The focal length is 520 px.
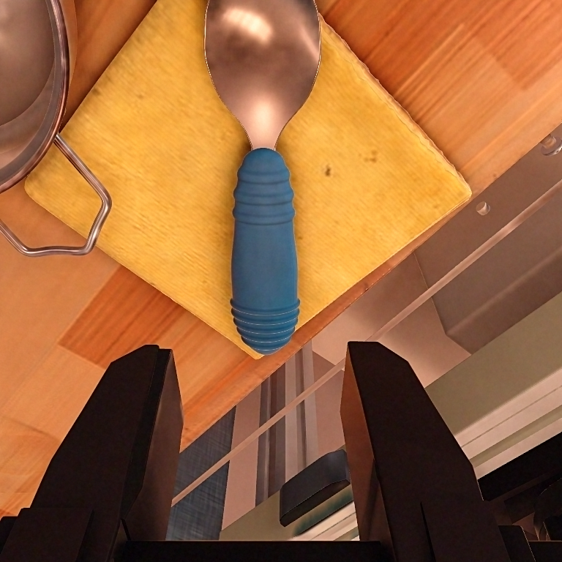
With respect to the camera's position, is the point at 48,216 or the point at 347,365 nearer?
the point at 347,365

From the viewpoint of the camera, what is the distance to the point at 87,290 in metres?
0.20

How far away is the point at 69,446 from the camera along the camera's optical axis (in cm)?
8.4

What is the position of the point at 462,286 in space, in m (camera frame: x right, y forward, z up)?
(0.162, 0.461, -0.005)

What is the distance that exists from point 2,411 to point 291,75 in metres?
0.20

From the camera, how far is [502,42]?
5.80 inches

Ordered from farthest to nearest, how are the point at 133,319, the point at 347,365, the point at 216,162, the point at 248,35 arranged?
1. the point at 133,319
2. the point at 216,162
3. the point at 248,35
4. the point at 347,365

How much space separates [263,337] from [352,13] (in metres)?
0.11

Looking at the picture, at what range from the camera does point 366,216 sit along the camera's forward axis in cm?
17.1

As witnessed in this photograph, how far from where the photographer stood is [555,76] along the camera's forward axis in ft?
0.50

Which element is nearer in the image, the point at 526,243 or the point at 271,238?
the point at 271,238

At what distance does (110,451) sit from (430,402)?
5.4 cm

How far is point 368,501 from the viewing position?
86mm

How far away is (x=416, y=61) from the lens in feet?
0.49

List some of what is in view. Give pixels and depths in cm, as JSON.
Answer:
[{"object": "spoon", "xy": [262, 71], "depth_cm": 14.4}]

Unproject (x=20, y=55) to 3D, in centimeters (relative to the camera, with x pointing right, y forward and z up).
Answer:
(-7.5, 14.9, 6.4)

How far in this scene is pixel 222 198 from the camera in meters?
0.17
